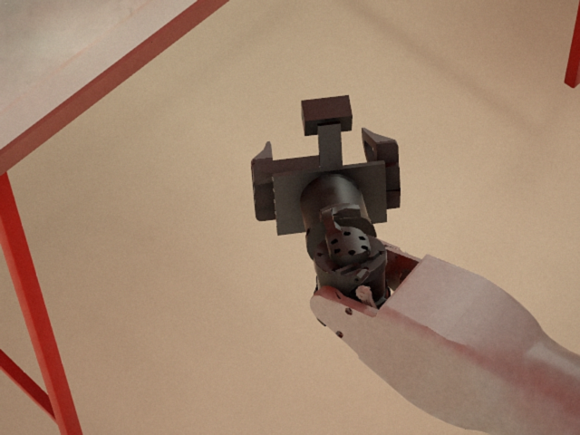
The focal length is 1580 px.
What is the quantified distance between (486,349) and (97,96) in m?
0.643

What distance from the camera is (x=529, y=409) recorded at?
1.255 metres

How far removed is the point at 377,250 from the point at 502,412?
0.172 meters

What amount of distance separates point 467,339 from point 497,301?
0.055m

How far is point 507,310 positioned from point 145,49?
24.52 inches

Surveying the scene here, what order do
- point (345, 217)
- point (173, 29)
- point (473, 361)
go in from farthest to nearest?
point (173, 29)
point (345, 217)
point (473, 361)

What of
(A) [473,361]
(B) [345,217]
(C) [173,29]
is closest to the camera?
(A) [473,361]

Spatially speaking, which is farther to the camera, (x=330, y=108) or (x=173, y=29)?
(x=173, y=29)

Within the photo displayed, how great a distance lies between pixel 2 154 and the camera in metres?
1.665

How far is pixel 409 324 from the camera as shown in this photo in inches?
50.03

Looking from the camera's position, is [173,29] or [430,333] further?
[173,29]

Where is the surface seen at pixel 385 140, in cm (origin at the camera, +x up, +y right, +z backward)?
(7.0, 8.8, -144.9)

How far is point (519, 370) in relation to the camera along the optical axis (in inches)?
49.68

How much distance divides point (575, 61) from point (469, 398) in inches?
65.29

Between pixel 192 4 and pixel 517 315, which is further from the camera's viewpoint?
pixel 192 4

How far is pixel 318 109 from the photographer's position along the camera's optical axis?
4.522ft

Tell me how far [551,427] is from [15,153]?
0.701 m

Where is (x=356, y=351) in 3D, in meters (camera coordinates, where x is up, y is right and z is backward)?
(-0.111, 0.055, -1.317)

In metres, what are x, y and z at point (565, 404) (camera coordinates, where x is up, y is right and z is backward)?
(-0.147, 0.217, -1.246)

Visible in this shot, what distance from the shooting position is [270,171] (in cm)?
143.1

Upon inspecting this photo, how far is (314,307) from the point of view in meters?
1.316

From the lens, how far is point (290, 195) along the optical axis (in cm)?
143.0

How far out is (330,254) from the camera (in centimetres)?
132.0
